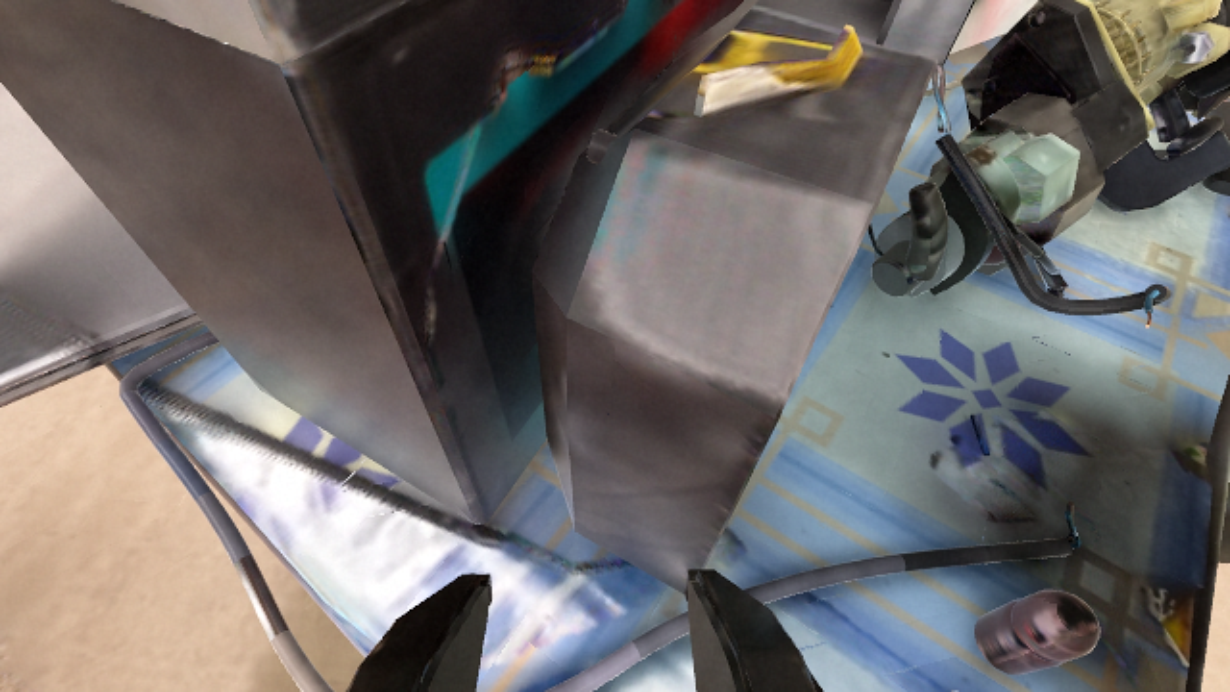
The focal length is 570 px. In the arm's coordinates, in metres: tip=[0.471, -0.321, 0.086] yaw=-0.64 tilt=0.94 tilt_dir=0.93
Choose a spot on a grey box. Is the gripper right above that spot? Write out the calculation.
Grey box: pixel (750, 212)
Spot straight below the gripper: (604, 666)
Gap right in the image ~ 0.026 m
Gap up in the image ~ 0.051 m
Image right, in the arm's axes = (cos(yaw), sin(yaw)) = (cos(-0.64), sin(-0.64)) = (0.802, -0.597)
Image up, in the arm's axes = (-sin(yaw), cos(yaw)) = (0.597, 0.802)
Move = gap right * image right + gap up * image up = 0.026 * (0.802, -0.597) + 0.051 * (0.597, 0.802) = (0.051, 0.025) m
Goal = tip + move = (0.471, -0.321) + (0.051, 0.025) = (0.522, -0.296) m
Distance to move = sqrt(0.051**2 + 0.025**2) = 0.057 m
Lined up (within 0.02 m)? 0.057 >= 0.02, so no
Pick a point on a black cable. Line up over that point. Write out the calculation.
Black cable: pixel (1117, 304)
Spot straight below the gripper: (604, 666)
Gap right in the image ~ 0.201 m
Gap up in the image ~ 0.121 m
Image right, in the arm's axes = (cos(yaw), sin(yaw)) = (cos(-0.64), sin(-0.64)) = (0.802, -0.597)
Image up, in the arm's axes = (-sin(yaw), cos(yaw)) = (0.597, 0.802)
Move = gap right * image right + gap up * image up = 0.201 * (0.802, -0.597) + 0.121 * (0.597, 0.802) = (0.233, -0.023) m
Goal = tip + move = (0.471, -0.321) + (0.233, -0.023) = (0.704, -0.344) m
Distance to move = sqrt(0.233**2 + (-0.023)**2) = 0.234 m
Lined up before the move (within 0.02 m)? 0.234 >= 0.02, so no
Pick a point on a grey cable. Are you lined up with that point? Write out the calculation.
Grey cable: pixel (239, 560)
Spot straight below the gripper: (604, 666)
Gap right in the image ~ -0.142 m
Gap up in the image ~ 0.036 m
Image right, in the arm's axes = (cos(yaw), sin(yaw)) = (cos(-0.64), sin(-0.64)) = (0.802, -0.597)
Image up, in the arm's axes = (-sin(yaw), cos(yaw)) = (0.597, 0.802)
Move = gap right * image right + gap up * image up = -0.142 * (0.802, -0.597) + 0.036 * (0.597, 0.802) = (-0.092, 0.114) m
Goal = tip + move = (0.471, -0.321) + (-0.092, 0.114) = (0.379, -0.207) m
Distance to move = sqrt((-0.092)**2 + 0.114**2) = 0.146 m
Lined up (within 0.02 m)? 0.146 >= 0.02, so no
